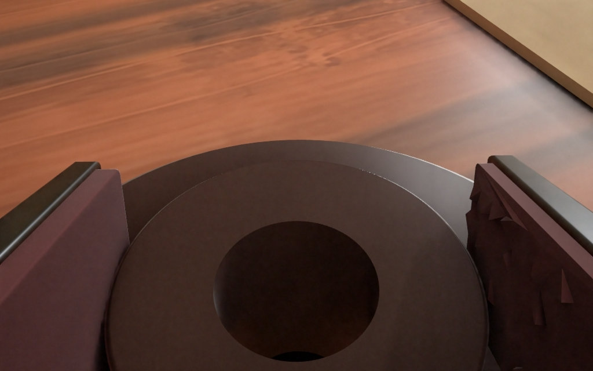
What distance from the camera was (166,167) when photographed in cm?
11.7

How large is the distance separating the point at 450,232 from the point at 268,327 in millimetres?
38

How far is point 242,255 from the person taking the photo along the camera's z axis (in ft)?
0.255

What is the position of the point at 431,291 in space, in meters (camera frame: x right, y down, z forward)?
(0.017, 0.013, 0.069)

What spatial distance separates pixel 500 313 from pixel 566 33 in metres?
0.182

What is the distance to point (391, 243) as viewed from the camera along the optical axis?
7.4 cm

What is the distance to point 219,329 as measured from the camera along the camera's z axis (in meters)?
0.065

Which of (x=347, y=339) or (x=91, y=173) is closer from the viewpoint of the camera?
(x=91, y=173)

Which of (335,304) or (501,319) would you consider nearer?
(501,319)

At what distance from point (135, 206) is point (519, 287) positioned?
2.89 inches

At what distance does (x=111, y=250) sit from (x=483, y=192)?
49 millimetres

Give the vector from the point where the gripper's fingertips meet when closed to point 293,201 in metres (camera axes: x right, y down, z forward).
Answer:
(0.000, -0.005, 0.001)

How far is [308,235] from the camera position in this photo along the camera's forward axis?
79 millimetres

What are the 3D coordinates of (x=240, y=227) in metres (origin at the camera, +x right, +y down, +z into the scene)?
(-0.008, 0.006, 0.076)

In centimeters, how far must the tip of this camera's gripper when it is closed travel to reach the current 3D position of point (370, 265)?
1.2

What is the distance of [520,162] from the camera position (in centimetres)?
7.3

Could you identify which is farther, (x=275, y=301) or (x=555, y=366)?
(x=275, y=301)

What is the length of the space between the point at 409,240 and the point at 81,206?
0.137 ft

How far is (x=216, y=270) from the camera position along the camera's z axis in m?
0.071

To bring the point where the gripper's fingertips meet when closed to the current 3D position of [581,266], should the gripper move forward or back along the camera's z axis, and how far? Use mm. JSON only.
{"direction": "back", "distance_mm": 31}

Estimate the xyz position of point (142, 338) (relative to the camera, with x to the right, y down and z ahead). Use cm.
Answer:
(-1.8, 1.8, 6.5)

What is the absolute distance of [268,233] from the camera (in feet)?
0.256

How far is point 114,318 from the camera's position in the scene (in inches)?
2.62

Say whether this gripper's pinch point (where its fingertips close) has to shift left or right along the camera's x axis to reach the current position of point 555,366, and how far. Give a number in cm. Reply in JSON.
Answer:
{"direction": "right", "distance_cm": 2.5}
